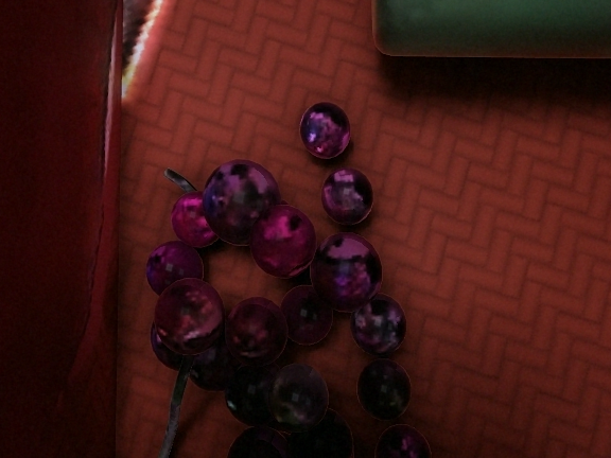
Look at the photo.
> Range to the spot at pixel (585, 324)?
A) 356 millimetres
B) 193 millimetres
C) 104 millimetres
B
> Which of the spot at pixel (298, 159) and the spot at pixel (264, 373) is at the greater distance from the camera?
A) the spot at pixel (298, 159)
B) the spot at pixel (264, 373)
A
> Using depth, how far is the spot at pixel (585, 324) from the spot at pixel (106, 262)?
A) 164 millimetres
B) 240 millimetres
A
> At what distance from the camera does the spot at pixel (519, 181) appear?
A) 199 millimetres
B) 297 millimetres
A
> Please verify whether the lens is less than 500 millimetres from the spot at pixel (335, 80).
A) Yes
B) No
A
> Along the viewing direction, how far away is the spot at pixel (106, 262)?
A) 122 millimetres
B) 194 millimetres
B
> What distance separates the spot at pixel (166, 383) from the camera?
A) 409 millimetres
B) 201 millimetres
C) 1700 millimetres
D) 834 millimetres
B
